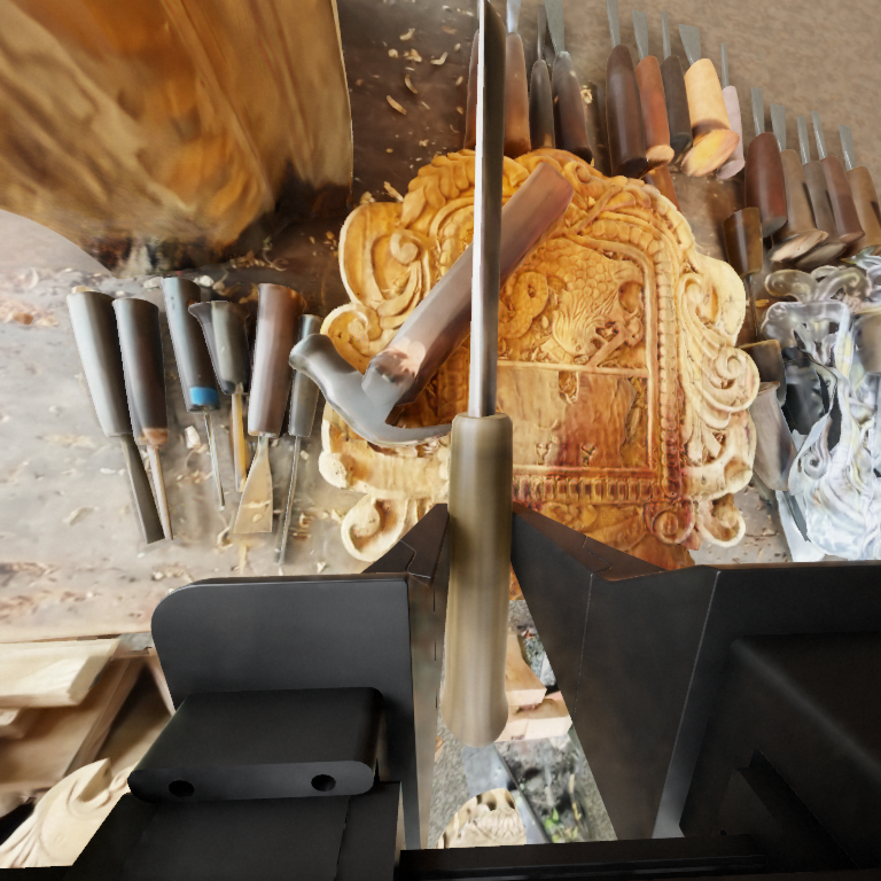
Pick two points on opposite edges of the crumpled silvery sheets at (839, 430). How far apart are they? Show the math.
Actual span ≈ 23.1 cm
Opposite edges: (821, 545), (853, 343)
Apparent span = sqrt((853 - 821)^2 + (545 - 343)^2) = 205 px
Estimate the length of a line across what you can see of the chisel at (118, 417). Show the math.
Actual span ≈ 20.8 cm
Opposite edges: (89, 291), (148, 543)
Apparent span = sqrt((148 - 89)^2 + (543 - 291)^2) = 259 px
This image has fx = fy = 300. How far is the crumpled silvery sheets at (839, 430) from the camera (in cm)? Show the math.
Depth = focal length * actual span / apparent span = 300 * 23.1 / 205 = 33.8 cm
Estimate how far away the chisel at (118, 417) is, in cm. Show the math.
Depth = focal length * actual span / apparent span = 300 * 20.8 / 259 = 24.1 cm
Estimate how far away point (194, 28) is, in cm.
15.3
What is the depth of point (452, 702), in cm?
10.9
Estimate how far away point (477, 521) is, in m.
0.087
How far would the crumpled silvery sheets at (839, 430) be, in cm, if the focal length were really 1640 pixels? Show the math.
Depth = focal length * actual span / apparent span = 1640 * 23.1 / 205 = 184.8 cm
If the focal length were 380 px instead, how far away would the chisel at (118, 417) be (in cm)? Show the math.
Depth = focal length * actual span / apparent span = 380 * 20.8 / 259 = 30.5 cm
